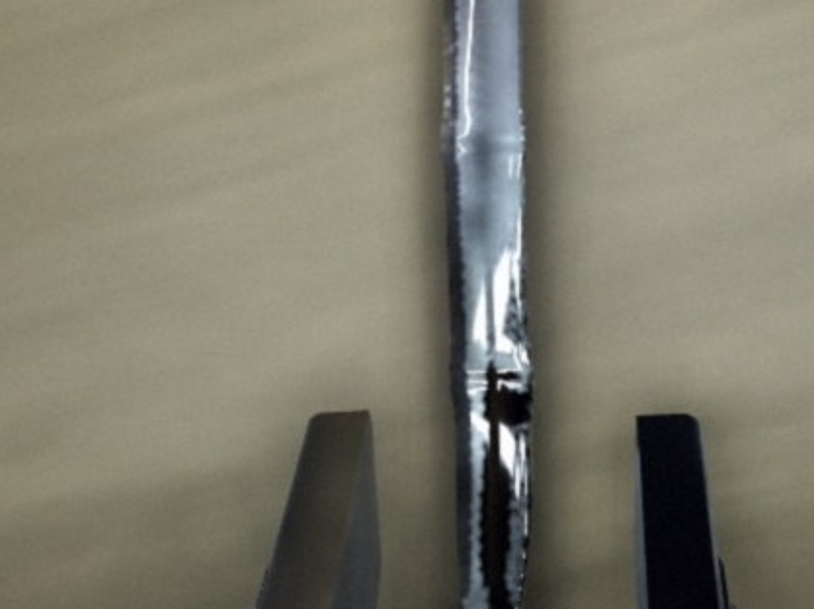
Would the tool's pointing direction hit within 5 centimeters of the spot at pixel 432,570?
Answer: Yes.
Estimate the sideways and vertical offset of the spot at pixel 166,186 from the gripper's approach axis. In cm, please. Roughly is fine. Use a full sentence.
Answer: In the tool frame, pointing the fingers straight at the spot at pixel 166,186 calls for a shift of 4 centimeters left and 2 centimeters up.
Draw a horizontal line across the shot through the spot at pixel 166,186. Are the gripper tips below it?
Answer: Yes.
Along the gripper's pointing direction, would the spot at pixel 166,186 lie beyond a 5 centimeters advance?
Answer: No.
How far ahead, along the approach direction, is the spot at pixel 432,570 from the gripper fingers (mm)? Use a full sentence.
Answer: Projected onto the approach axis, the distance from the fingertips to the spot at pixel 432,570 comes to 12 millimeters.
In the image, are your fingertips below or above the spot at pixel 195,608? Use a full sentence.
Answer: In the image, the fingertips are above the spot at pixel 195,608.
